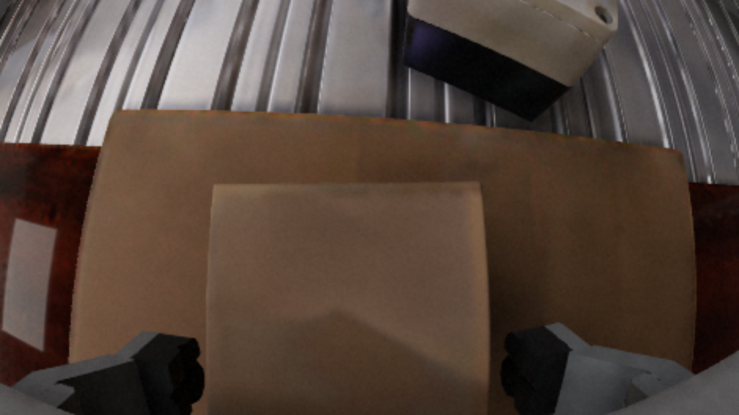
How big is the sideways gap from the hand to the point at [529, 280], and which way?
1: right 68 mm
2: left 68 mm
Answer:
1
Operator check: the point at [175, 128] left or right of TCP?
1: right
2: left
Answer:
2
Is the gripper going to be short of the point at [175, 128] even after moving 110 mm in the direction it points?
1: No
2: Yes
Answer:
1
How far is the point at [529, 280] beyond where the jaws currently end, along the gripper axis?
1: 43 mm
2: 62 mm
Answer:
1
